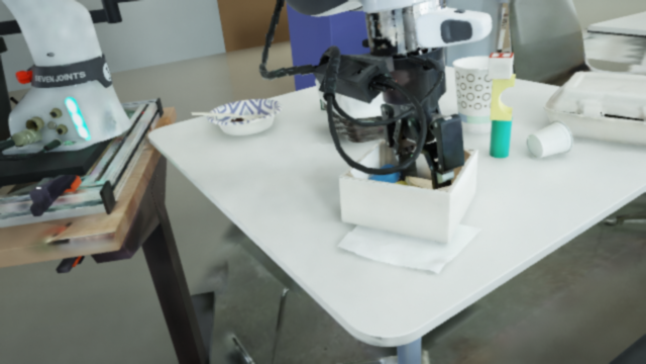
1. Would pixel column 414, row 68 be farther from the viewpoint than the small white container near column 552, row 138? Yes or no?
no
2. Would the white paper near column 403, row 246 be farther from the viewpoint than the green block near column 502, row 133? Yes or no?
no
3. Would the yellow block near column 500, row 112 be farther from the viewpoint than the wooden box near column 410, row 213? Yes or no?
yes
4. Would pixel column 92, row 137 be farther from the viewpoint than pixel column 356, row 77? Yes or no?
yes
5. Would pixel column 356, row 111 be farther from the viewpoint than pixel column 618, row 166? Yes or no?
yes
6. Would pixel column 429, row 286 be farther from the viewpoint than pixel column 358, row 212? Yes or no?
no
